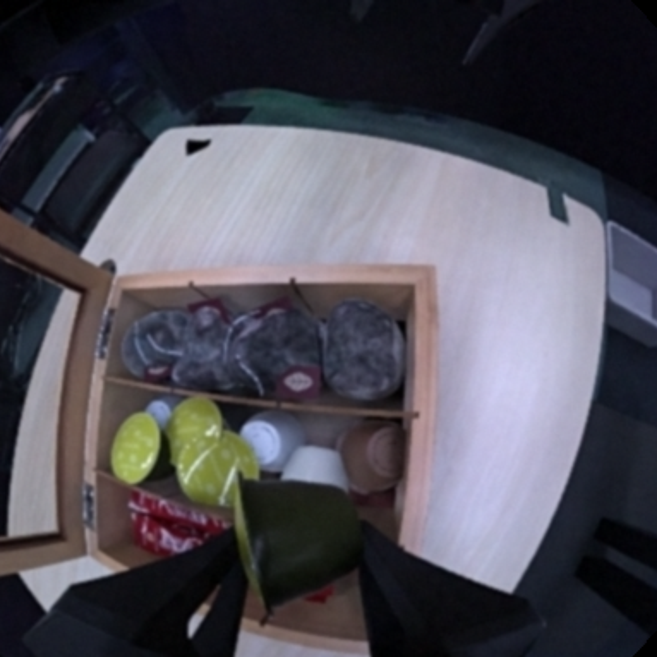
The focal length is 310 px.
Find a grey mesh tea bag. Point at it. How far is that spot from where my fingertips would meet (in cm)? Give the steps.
Where the fingertips would meet: at (304, 533), depth ≈ 9.9 cm
Grey mesh tea bag: at (367, 355), depth ≈ 17.7 cm
Ahead = object depth − fingertip depth = 17.7 − 9.9 = 7.8 cm
Right of the fingertips ≈ 3.4 cm
Down from the fingertips ≈ -6.0 cm
Total distance = √(ahead² + right² + down²) = √(7.8² + 3.4² + (-6.0)²) = 10.4 cm
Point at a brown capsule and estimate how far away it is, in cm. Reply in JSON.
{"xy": [364, 457], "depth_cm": 16.1}
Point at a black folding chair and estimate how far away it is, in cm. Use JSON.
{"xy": [59, 126], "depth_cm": 52.6}
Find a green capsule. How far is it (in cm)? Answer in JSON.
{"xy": [283, 518], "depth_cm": 7.6}
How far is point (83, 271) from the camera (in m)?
0.180
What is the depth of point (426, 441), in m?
0.138
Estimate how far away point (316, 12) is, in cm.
61.0
